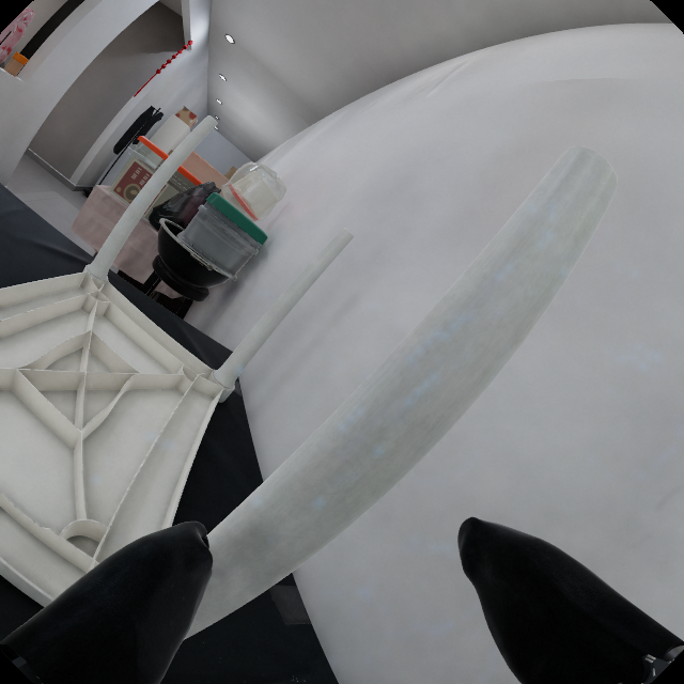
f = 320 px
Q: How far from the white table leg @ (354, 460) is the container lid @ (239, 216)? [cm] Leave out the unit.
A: 118.5
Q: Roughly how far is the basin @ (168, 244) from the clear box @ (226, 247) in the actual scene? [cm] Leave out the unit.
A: 23.0
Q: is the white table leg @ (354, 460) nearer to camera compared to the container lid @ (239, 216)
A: Yes.
